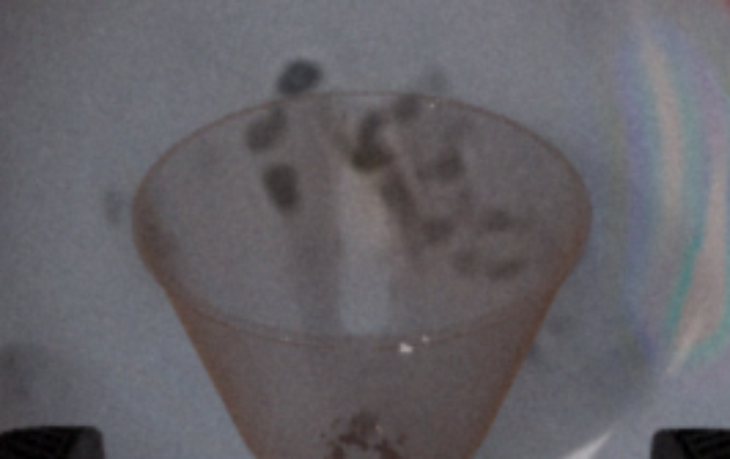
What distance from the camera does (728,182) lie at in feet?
0.617

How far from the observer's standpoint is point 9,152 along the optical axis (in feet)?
0.631

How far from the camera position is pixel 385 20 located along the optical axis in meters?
0.186

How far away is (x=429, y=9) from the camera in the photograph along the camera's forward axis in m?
0.185

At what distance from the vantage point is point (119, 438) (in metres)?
0.209

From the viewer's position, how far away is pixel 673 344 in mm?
199

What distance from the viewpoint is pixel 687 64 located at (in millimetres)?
184

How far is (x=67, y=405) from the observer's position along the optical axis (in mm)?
205

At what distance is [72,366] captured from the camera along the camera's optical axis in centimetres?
20.5

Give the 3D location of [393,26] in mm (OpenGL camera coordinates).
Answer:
(5, 34, -186)
